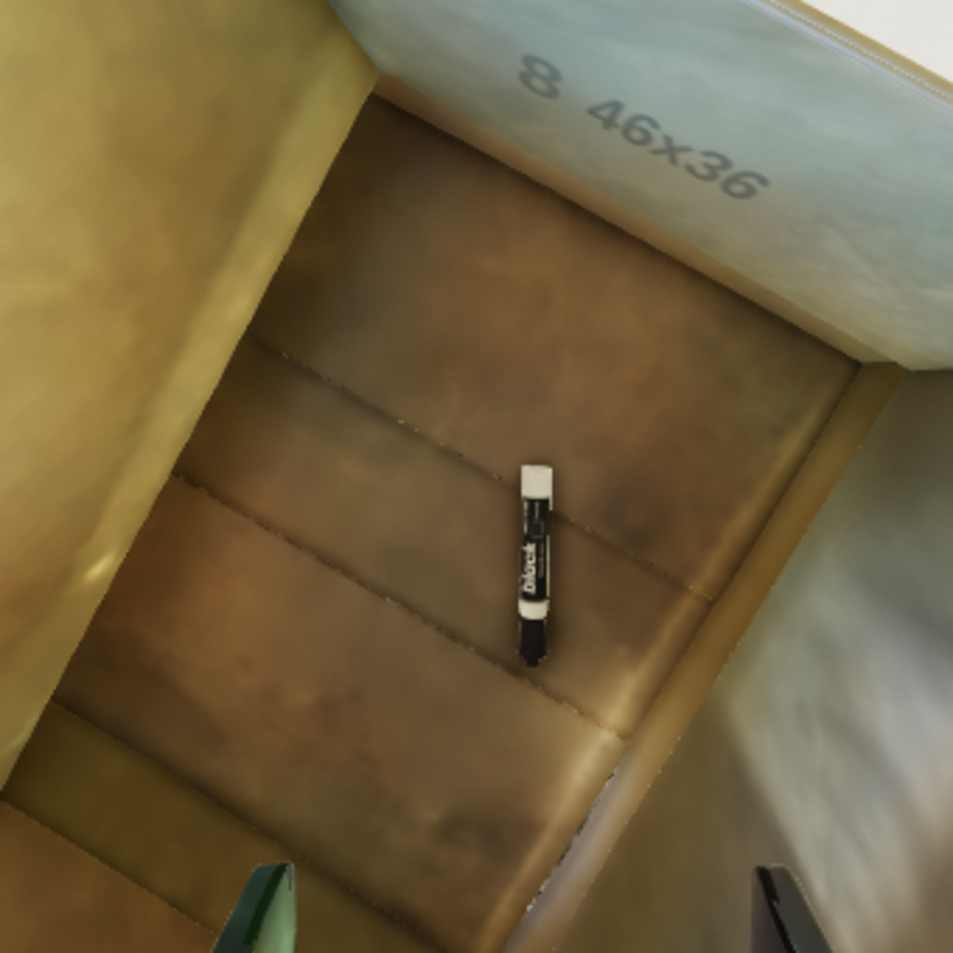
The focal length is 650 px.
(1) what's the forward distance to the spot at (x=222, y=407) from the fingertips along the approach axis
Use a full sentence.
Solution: Depth-wise, along the approach, the spot at (x=222, y=407) lies in front of the fingers by 29.6 cm.
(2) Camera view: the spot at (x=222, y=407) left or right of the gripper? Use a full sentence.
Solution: The lateral correction needed for the spot at (x=222, y=407) is to the left.
